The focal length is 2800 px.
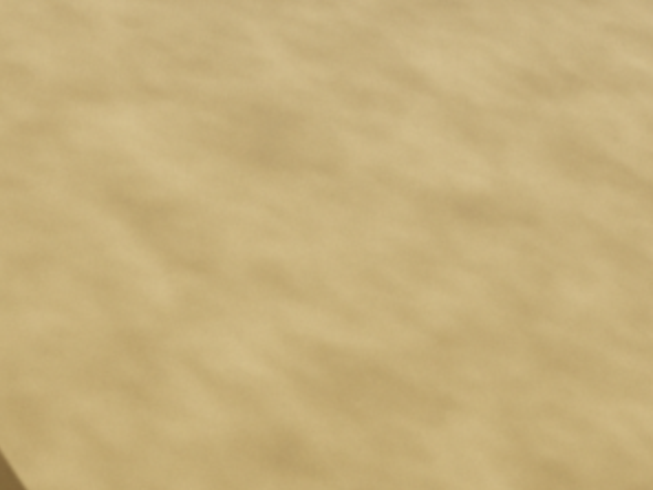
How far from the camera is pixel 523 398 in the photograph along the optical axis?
740 mm

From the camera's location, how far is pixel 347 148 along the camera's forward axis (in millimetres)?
825

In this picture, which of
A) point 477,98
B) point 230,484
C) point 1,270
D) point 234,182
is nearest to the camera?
point 230,484

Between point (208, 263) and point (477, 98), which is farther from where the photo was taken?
point (477, 98)

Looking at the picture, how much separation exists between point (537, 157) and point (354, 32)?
7.6 centimetres

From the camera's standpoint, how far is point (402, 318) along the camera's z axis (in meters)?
0.753

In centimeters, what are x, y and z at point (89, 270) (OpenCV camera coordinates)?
(-6.1, 0.7, 71.9)

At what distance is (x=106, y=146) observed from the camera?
2.547ft

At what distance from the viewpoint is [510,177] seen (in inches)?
33.30

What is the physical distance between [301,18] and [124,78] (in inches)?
3.69

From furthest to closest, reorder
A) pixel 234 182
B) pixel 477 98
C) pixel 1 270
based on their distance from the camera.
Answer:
pixel 477 98, pixel 234 182, pixel 1 270

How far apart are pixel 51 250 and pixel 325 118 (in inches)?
5.57

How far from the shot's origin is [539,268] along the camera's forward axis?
2.637 feet

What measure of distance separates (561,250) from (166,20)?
0.464ft

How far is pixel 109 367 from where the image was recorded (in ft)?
2.245

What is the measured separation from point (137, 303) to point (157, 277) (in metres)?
0.016

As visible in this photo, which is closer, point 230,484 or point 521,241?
point 230,484

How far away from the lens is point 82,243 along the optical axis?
729 mm

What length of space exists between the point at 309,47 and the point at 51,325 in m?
0.210

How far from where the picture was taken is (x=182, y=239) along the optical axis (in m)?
0.748

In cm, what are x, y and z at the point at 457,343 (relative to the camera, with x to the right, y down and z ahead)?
(3.5, 2.6, 75.2)

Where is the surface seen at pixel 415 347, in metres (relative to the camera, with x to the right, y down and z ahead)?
(0.024, 0.027, 0.743)

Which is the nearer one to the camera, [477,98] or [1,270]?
[1,270]
